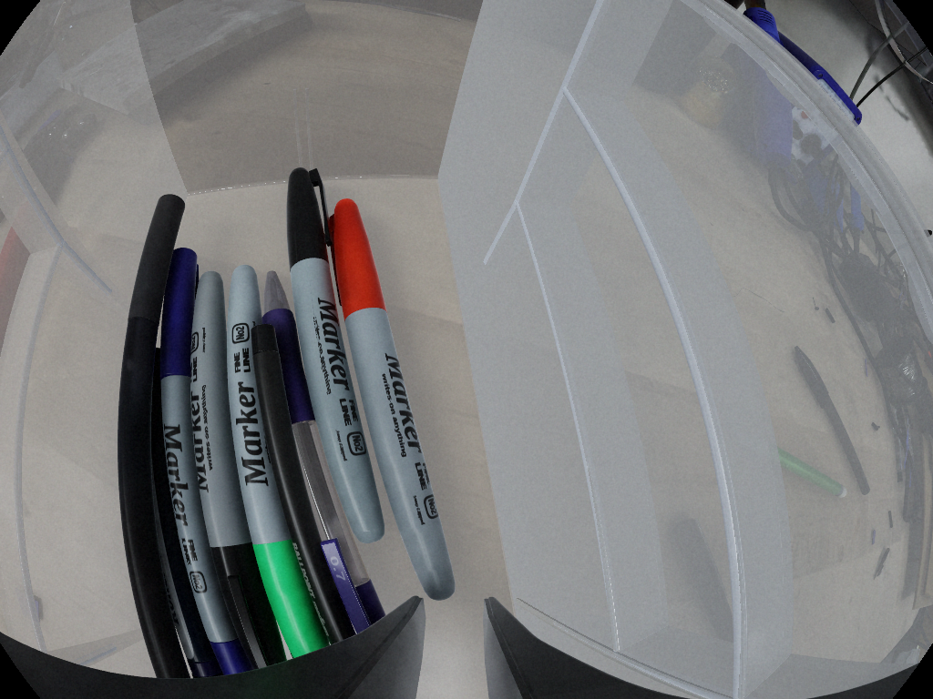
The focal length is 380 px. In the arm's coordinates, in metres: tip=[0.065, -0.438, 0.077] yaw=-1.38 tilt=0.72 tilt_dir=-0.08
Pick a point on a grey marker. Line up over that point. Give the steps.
Grey marker: at (357, 501)
Going straight down, the gripper lands at: (445, 595)
Offset right in the image ~ -0.026 m
Offset up in the image ~ 0.029 m
Image right, in the arm's axes = (cos(yaw), sin(yaw)) = (cos(-1.38), sin(-1.38)) = (0.190, -0.982)
Image up, in the arm's axes = (-sin(yaw), cos(yaw)) = (0.982, 0.190)
Move = offset right * image right + offset up * image up = -0.026 * (0.190, -0.982) + 0.029 * (0.982, 0.190) = (0.024, 0.031) m
Target = tip + move = (0.065, -0.438) + (0.024, 0.031) = (0.089, -0.407) m
Length of the move = sqrt(0.024**2 + 0.031**2) = 0.039 m
Lined up already (within 0.02 m)? 0.039 >= 0.02, so no
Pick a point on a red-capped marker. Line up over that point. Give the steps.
Red-capped marker: at (407, 478)
Going straight down, the gripper lands at: (445, 595)
Offset right in the image ~ -0.012 m
Offset up in the image ~ 0.036 m
Image right, in the arm's axes = (cos(yaw), sin(yaw)) = (cos(-1.38), sin(-1.38)) = (0.190, -0.982)
Image up, in the arm's axes = (-sin(yaw), cos(yaw)) = (0.982, 0.190)
Move = offset right * image right + offset up * image up = -0.012 * (0.190, -0.982) + 0.036 * (0.982, 0.190) = (0.033, 0.019) m
Target = tip + move = (0.065, -0.438) + (0.033, 0.019) = (0.098, -0.419) m
Length of the move = sqrt(0.033**2 + 0.019**2) = 0.038 m
Lined up already (within 0.02 m)? 0.038 >= 0.02, so no
